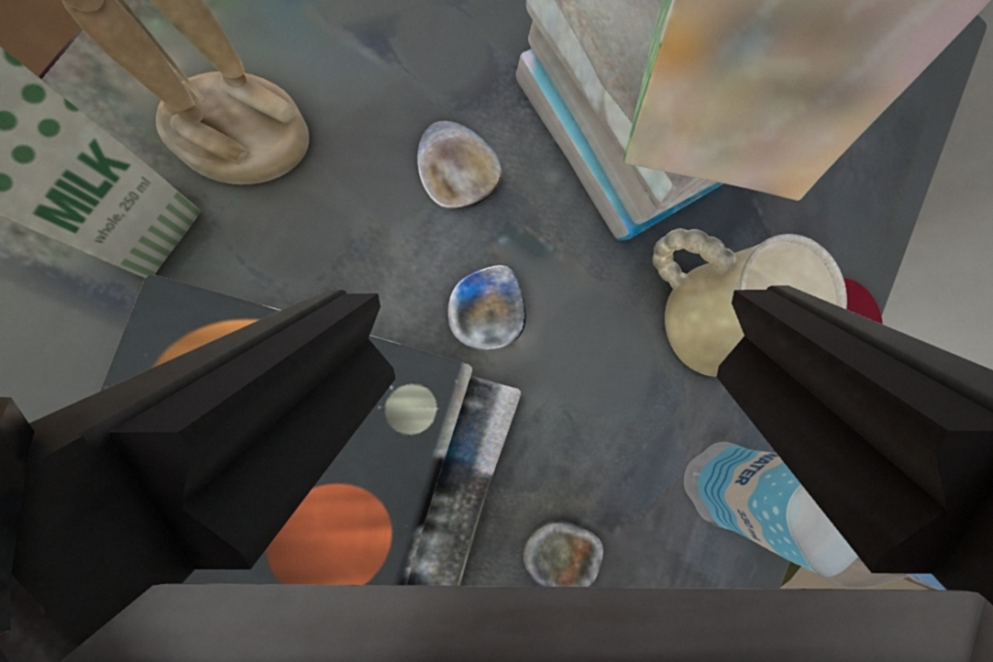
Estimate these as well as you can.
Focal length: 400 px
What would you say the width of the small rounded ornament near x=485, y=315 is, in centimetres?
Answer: 5.5 centimetres
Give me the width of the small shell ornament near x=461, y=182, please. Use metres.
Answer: 0.058 metres
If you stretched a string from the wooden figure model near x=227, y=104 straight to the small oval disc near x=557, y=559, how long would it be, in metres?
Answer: 0.357 metres
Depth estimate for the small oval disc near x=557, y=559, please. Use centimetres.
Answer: 28.7 centimetres
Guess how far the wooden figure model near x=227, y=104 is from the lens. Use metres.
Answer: 0.238 metres
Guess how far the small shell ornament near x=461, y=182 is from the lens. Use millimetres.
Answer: 284 millimetres
